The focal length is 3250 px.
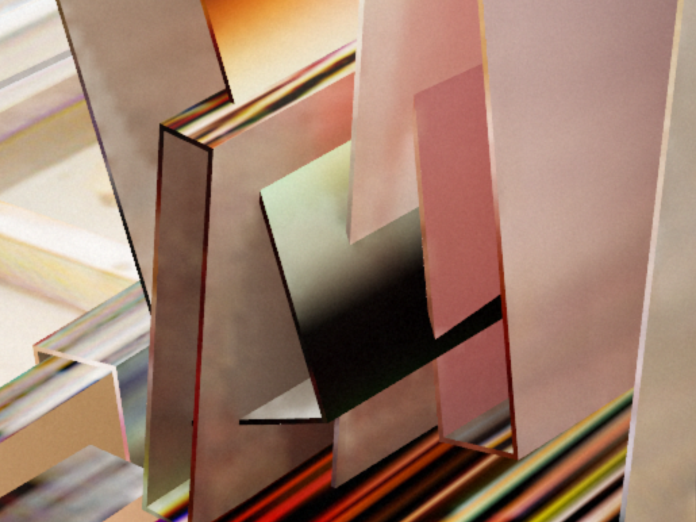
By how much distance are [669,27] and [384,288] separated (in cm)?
10.4

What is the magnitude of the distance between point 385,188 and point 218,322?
0.055m

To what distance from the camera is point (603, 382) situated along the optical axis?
0.831m

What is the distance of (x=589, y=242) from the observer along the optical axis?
81.6cm

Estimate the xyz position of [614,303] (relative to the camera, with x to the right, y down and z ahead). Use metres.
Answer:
(0.068, 0.011, 0.829)

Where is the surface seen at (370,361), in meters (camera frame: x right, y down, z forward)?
(0.006, 0.025, 0.793)

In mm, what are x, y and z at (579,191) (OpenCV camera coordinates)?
(58, -17, 809)

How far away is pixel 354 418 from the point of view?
820 mm

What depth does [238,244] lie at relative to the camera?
769 mm

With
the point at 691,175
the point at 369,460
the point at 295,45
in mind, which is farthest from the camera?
the point at 369,460

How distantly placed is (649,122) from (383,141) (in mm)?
82

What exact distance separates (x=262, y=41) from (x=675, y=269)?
0.372 feet

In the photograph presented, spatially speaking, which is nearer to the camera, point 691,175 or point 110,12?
point 691,175

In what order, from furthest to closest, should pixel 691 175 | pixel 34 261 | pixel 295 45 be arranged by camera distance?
pixel 34 261 > pixel 295 45 > pixel 691 175

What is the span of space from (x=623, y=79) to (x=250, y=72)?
0.105 meters

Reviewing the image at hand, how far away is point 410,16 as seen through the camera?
774 millimetres

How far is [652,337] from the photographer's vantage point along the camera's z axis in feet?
2.434

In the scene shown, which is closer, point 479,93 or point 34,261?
point 479,93

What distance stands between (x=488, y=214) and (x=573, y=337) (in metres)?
0.038

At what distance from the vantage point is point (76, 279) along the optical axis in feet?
6.935

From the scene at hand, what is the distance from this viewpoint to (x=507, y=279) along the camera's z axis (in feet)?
2.593

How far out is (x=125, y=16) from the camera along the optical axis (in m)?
0.804
